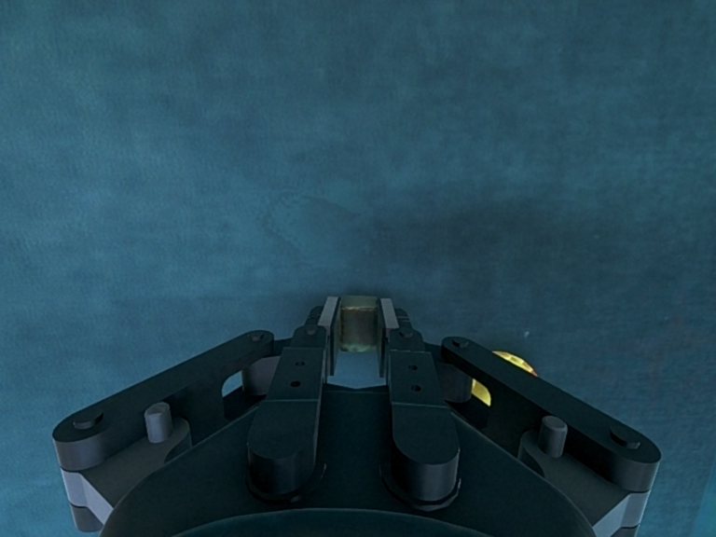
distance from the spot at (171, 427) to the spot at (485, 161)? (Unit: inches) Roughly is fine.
7 inches.
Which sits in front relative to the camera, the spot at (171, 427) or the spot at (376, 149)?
The spot at (171, 427).
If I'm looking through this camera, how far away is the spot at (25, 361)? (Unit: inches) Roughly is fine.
8 inches.
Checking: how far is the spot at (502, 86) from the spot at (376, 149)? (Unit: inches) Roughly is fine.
3 inches.
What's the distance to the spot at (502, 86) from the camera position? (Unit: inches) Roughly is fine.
6 inches.
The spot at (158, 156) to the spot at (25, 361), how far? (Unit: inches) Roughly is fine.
6 inches.
